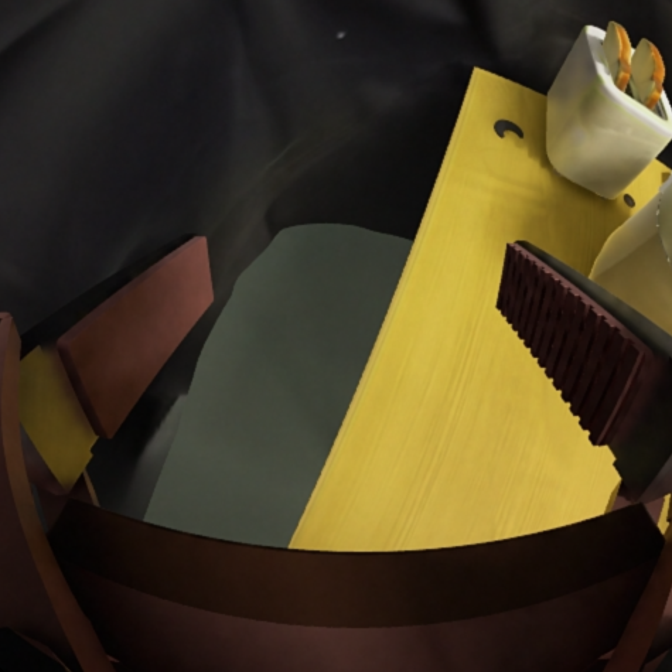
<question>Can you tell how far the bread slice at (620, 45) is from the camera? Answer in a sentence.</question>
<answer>The bread slice at (620, 45) sits 8.0 in from the camera.</answer>
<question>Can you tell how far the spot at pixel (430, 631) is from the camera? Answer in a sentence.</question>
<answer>The spot at pixel (430, 631) sits 0.6 in from the camera.</answer>
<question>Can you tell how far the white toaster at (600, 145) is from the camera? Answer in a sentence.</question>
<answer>The white toaster at (600, 145) sits 11.5 in from the camera.</answer>
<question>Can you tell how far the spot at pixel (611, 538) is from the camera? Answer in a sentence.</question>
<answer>The spot at pixel (611, 538) sits 0.7 in from the camera.</answer>
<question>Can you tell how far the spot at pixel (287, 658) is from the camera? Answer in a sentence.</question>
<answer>The spot at pixel (287, 658) sits 0.5 in from the camera.</answer>
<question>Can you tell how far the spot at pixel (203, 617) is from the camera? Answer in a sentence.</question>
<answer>The spot at pixel (203, 617) sits 0.6 in from the camera.</answer>
